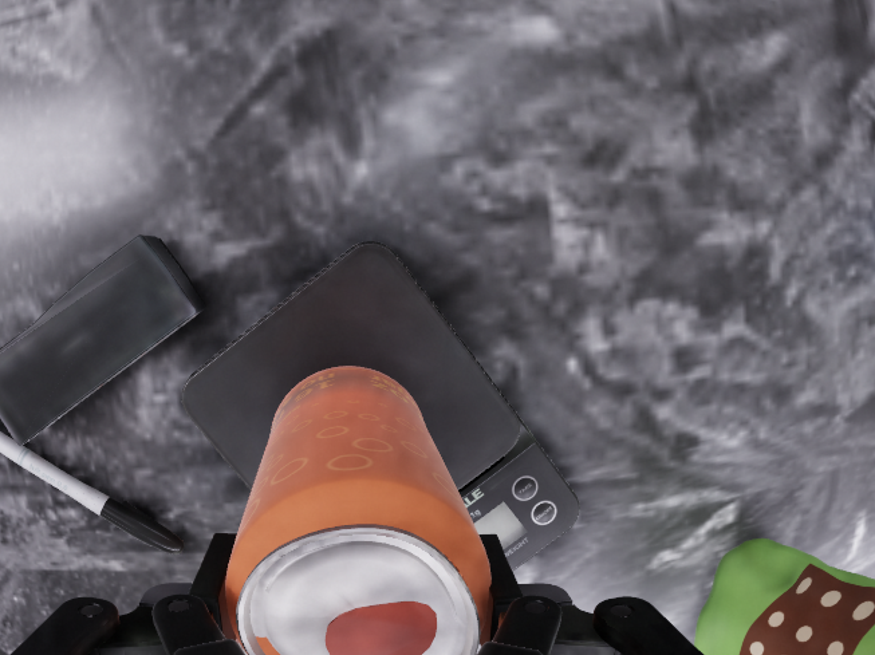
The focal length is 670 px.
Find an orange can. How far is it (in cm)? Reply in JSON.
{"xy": [345, 581], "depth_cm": 13.3}
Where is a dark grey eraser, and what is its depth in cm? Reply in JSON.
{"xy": [40, 390], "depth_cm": 31.5}
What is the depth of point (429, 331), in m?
0.31
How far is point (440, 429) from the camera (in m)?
0.32
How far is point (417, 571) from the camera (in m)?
0.13
